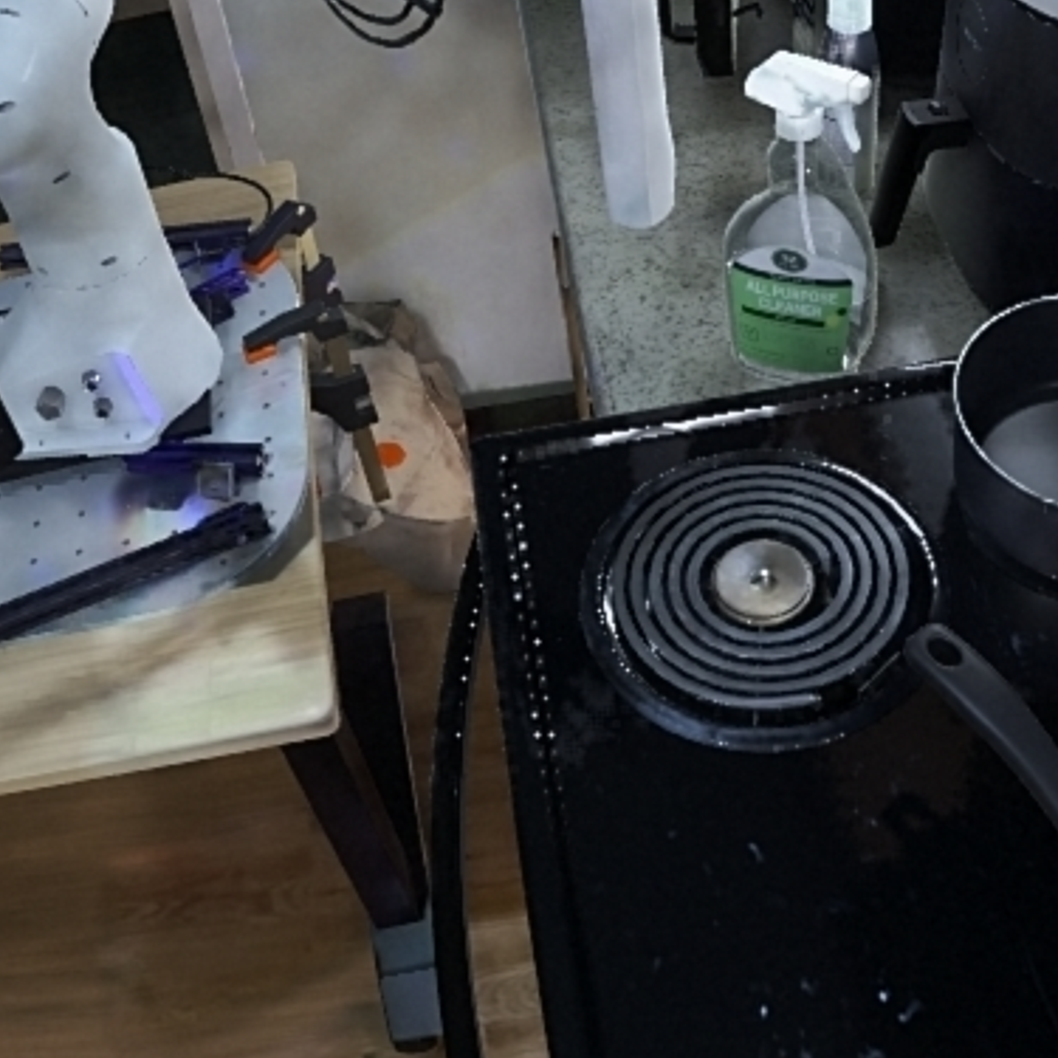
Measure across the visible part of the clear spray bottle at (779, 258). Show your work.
Actual span ≈ 11.4 cm
Endpoints: (722, 258), (877, 258)
Span in the image = 877 − 722 = 155 px
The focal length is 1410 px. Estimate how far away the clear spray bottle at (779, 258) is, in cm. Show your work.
Distance from the camera = focal length × actual span / span in the image = 1410 × 11.4 / 155 = 103.7 cm
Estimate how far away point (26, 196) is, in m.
0.92
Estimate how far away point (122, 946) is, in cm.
166.6
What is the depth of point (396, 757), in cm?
170.3
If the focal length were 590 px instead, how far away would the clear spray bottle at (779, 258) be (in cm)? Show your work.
Distance from the camera = focal length × actual span / span in the image = 590 × 11.4 / 155 = 43.4 cm
